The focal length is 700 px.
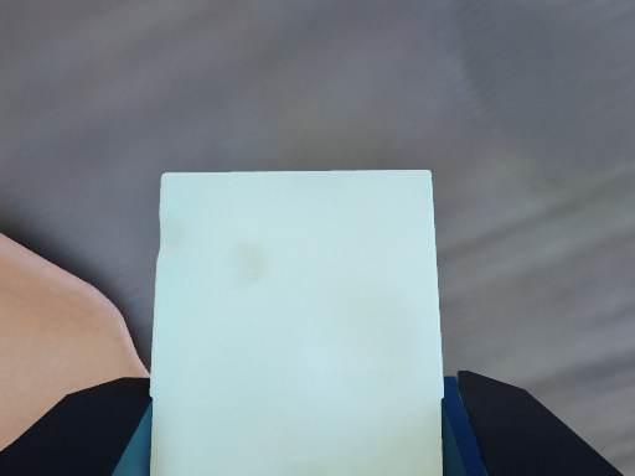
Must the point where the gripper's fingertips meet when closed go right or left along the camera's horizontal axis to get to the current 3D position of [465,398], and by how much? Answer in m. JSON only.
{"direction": "right", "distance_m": 0.020}

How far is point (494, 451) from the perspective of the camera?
0.238 feet

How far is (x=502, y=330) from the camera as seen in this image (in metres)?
0.168

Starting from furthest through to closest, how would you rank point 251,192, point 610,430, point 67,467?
point 610,430 → point 251,192 → point 67,467

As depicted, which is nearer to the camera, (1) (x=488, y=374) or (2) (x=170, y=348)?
(2) (x=170, y=348)

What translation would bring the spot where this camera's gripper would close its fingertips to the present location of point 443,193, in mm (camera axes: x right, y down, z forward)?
(31, -37, 60)

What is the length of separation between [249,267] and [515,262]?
0.292ft

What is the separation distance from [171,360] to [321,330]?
19mm

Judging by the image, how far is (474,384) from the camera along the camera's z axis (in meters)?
0.089

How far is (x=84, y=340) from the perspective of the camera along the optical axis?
0.166 m

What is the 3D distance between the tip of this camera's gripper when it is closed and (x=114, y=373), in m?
0.085

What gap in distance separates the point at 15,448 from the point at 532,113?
120 millimetres

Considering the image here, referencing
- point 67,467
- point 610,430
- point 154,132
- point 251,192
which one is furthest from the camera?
point 610,430

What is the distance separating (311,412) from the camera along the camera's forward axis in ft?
0.282

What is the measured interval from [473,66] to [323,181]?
69 mm

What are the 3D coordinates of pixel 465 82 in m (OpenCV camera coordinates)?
(0.031, -0.033, 0.148)

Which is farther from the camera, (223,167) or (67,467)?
(223,167)

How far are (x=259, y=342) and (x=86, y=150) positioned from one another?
0.085 meters

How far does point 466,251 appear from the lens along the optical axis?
0.161m

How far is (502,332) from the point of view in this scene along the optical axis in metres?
0.168

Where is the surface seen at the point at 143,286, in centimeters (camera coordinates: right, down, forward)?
(-4.1, 1.2, 16.5)

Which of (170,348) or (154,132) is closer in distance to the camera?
(170,348)

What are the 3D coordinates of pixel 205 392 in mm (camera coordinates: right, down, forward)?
(-14, 19, 86)

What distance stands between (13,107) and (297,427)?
4.10 inches

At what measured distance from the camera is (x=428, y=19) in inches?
5.68

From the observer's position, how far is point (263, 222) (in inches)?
3.63

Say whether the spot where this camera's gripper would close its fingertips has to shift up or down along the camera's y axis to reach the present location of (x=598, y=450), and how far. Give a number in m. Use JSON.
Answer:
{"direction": "down", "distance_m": 0.027}
